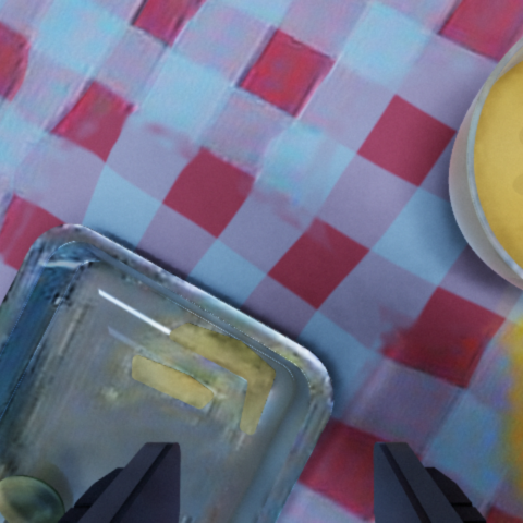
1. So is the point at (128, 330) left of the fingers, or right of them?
left
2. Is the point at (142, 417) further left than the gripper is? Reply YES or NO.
YES
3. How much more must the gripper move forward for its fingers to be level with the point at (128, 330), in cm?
11.0 cm
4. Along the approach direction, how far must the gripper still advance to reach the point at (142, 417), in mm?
107 mm
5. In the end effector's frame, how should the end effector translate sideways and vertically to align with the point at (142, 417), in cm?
left: 8.1 cm, down: 3.4 cm
